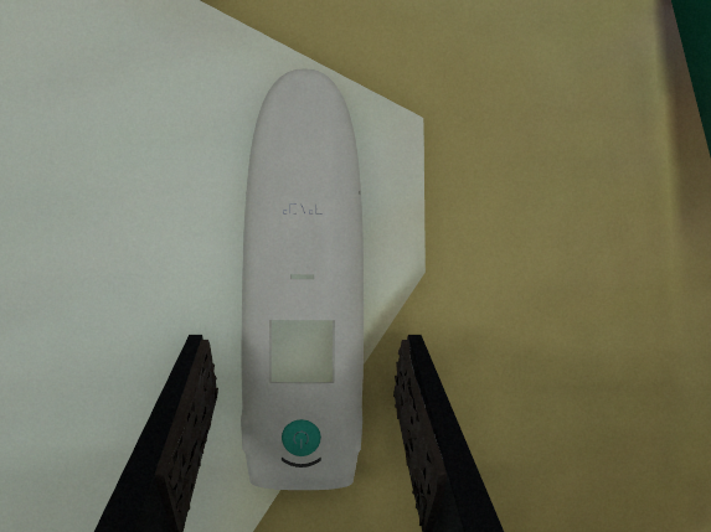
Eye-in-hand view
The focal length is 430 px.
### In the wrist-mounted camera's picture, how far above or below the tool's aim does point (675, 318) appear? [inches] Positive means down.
-0.4

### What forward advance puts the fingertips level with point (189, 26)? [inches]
2.4

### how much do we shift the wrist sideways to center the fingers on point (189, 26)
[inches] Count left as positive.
+1.5

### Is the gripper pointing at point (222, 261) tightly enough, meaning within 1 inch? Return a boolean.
False

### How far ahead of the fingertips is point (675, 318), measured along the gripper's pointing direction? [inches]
0.6

